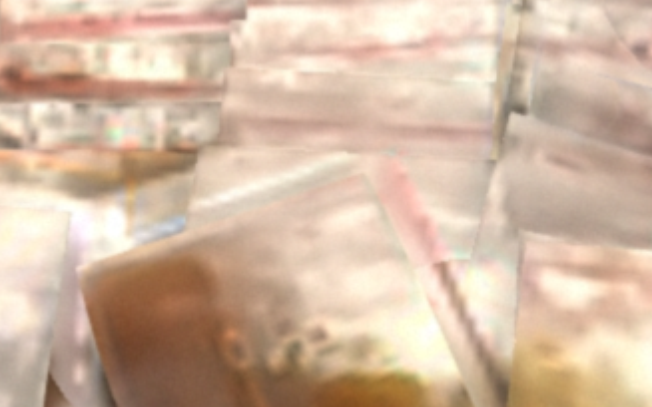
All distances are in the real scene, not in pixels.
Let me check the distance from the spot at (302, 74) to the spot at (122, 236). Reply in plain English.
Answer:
Taking depth into account, the spot at (302, 74) and the spot at (122, 236) are 64 mm apart.
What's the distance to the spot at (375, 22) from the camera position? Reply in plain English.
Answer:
In this image, the depth of the spot at (375, 22) is roughly 292 mm.
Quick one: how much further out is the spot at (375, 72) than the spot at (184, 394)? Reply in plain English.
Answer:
The depth of the spot at (375, 72) minus the depth of the spot at (184, 394) comes out to 46 mm.
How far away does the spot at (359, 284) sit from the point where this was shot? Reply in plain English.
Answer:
Judging by eye, the spot at (359, 284) is 259 mm from the camera.
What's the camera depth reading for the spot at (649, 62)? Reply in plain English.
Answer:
The spot at (649, 62) is at a depth of 289 mm.
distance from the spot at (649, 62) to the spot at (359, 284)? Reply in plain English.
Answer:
The straight-line distance between the spot at (649, 62) and the spot at (359, 284) is 99 mm.
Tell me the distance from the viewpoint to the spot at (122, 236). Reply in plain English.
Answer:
In this image, the depth of the spot at (122, 236) is roughly 268 mm.
